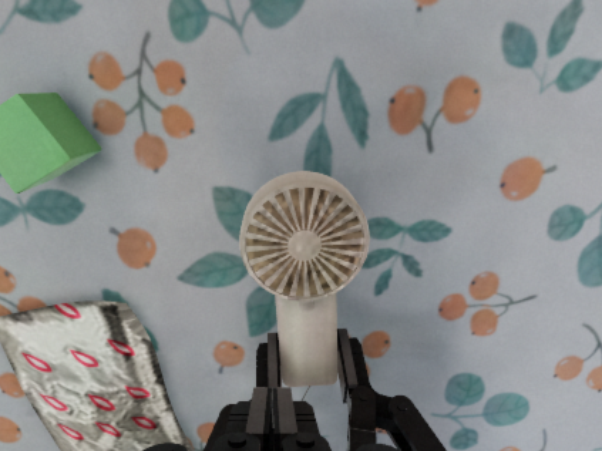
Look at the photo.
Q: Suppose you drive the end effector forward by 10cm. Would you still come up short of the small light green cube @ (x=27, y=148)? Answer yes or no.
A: No.
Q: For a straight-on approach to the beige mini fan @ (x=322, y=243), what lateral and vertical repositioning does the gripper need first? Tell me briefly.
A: Move 2cm right and 6cm up.
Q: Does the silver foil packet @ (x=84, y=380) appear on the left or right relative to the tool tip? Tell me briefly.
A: I'd say left.
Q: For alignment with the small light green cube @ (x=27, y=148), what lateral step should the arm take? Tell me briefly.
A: Should be 12cm left.
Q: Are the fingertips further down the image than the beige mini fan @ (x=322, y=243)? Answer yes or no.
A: Yes.
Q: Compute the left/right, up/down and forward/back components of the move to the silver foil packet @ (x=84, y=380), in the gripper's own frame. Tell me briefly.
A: You'd move 14cm left, 4cm down and 14cm forward.
